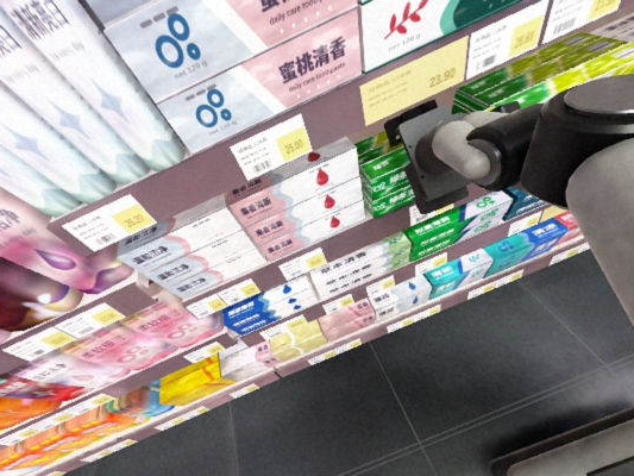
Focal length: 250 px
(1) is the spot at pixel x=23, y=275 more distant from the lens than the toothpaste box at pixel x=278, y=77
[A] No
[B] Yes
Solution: [B] Yes
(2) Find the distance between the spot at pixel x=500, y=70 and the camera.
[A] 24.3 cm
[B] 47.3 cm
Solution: [B] 47.3 cm
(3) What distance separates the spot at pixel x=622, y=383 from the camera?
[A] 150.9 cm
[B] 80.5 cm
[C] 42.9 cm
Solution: [B] 80.5 cm
